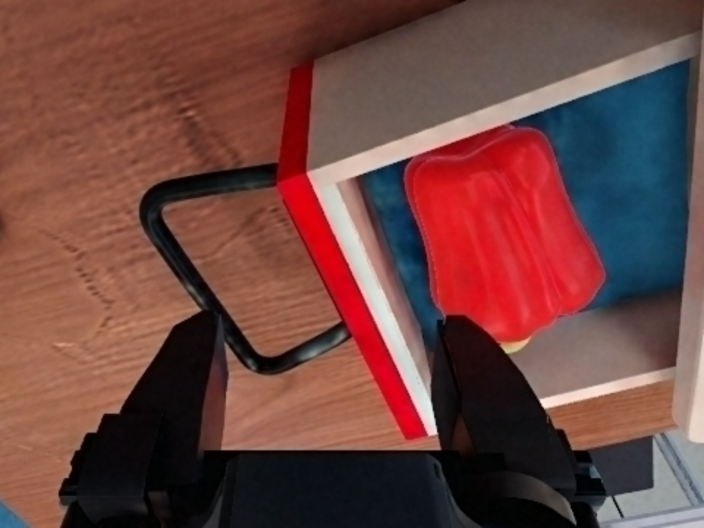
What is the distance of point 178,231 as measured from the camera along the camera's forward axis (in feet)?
0.833

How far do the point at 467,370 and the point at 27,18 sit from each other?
0.191 metres

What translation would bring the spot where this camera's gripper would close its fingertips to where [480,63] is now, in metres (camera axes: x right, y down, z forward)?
(0.041, -0.074, 0.011)

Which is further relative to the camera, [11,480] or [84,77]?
[11,480]

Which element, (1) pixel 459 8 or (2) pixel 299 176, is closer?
(2) pixel 299 176

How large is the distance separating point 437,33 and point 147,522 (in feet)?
0.532

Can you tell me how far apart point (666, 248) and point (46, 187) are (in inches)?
9.45

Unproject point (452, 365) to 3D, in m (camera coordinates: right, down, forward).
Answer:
(0.022, 0.022, 0.127)

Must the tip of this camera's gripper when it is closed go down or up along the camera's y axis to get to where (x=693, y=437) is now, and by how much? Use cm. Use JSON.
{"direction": "down", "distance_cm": 3.5}

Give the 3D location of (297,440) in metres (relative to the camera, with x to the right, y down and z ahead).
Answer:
(-0.033, 0.106, 0.347)

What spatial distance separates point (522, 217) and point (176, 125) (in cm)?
14.0

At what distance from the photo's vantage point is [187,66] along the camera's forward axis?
0.211m

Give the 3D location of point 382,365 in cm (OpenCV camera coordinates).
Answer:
(1.0, 3.3, 18.8)

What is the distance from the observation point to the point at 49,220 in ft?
0.810

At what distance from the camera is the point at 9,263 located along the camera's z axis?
0.259 m

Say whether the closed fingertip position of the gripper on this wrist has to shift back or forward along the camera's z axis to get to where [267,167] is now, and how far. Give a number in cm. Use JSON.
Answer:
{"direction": "forward", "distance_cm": 4.2}

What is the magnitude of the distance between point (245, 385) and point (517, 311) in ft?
0.634

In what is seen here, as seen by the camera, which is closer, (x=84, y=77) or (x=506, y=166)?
(x=506, y=166)

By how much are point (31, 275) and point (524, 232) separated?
22.4 cm

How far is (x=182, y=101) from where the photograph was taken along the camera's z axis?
21.9 cm

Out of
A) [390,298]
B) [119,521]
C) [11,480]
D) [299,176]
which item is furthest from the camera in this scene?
[11,480]

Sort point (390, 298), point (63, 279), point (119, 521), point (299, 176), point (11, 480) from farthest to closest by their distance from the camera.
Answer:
point (11, 480) > point (63, 279) > point (390, 298) > point (299, 176) > point (119, 521)

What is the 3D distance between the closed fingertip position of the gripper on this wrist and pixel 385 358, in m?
0.043

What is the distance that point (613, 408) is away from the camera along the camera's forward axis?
1.123ft

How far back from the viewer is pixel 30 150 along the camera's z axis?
22.7 cm

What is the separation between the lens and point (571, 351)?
8.30 inches

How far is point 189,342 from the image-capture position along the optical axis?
12.9cm
